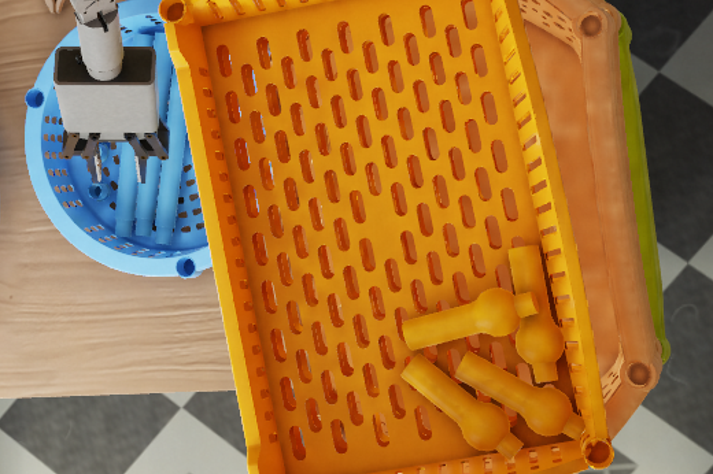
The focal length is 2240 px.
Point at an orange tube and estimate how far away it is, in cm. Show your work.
Location: (550, 343)
Endpoints: (532, 245), (543, 382)
Size in the image = √((543 - 532)² + (382 - 245)²) = 137 px
Real size ≈ 11.3 cm
Depth = focal length · real size / size in the image = 2240 · 11.3 / 137 = 184.8 cm
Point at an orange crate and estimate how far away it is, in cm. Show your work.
Location: (385, 226)
Endpoints: (211, 260), (564, 193)
Size in the image = √((564 - 211)² + (260 - 193)²) = 359 px
Real size ≈ 30.3 cm
Depth = focal length · real size / size in the image = 2240 · 30.3 / 359 = 189.1 cm
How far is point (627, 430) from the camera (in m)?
2.895
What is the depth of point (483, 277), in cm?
190.0
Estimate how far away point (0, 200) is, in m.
2.460
